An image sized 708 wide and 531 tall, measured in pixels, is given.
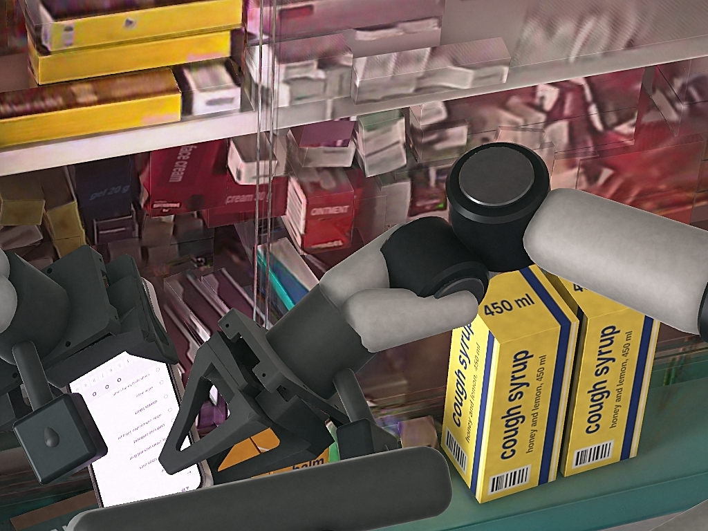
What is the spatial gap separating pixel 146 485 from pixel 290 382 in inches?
5.21

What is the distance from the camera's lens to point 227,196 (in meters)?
1.996

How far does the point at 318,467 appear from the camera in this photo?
115.5cm

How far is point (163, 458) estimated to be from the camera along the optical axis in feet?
5.051

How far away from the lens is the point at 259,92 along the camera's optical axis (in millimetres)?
1724

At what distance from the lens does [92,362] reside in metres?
1.519

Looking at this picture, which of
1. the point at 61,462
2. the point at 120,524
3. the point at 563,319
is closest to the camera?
the point at 120,524

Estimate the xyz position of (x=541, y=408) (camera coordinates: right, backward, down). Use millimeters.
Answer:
(143, -1903, 109)

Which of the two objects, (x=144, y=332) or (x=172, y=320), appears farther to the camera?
(x=172, y=320)

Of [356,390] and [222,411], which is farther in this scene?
[222,411]

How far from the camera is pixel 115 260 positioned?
155.3 centimetres

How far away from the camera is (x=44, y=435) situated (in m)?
1.466

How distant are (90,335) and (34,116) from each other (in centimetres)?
27.2

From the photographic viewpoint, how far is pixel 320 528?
1144 millimetres

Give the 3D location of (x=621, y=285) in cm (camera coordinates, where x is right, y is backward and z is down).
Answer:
(15.9, -148.9, 1.2)

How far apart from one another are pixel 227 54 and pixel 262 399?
352mm

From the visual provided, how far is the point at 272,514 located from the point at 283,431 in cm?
42.3
